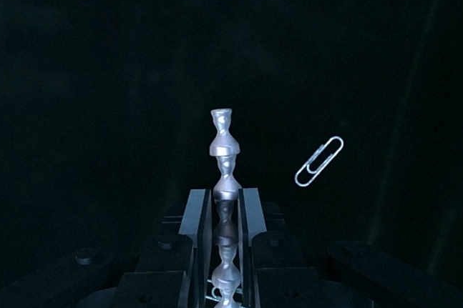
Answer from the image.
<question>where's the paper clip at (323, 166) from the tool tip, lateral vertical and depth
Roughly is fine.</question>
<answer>right: 0.04m, then up: 0.01m, then forward: 0.04m</answer>
